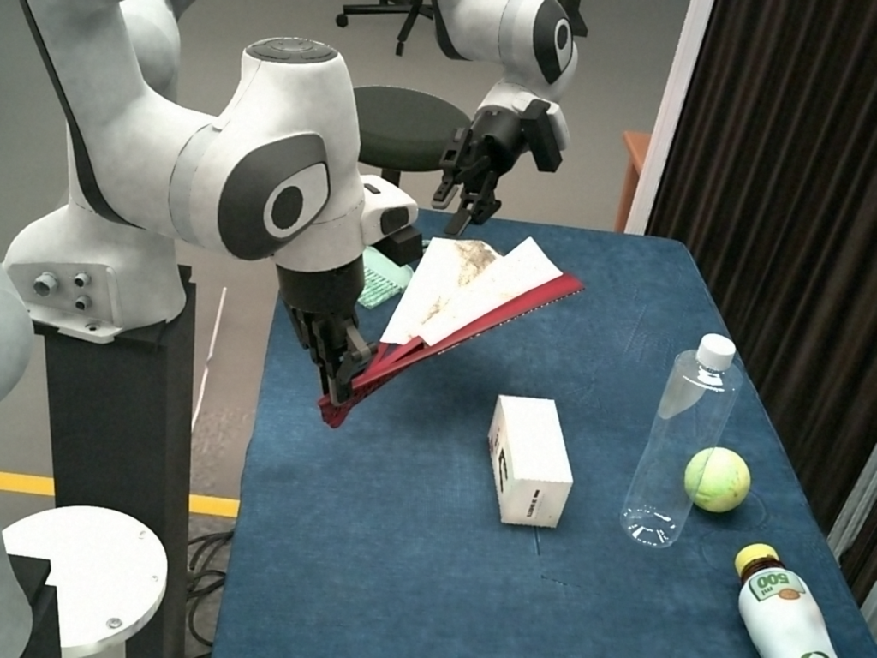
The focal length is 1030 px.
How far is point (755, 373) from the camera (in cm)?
167.5
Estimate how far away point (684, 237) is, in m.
1.637
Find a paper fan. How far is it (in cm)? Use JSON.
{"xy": [464, 285], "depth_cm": 114.3}
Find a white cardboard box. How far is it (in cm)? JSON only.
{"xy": [536, 462], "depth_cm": 100.7}
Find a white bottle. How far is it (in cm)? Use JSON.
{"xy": [785, 631], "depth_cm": 88.4}
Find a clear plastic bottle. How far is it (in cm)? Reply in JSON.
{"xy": [701, 425], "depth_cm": 92.7}
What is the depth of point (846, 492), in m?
1.689
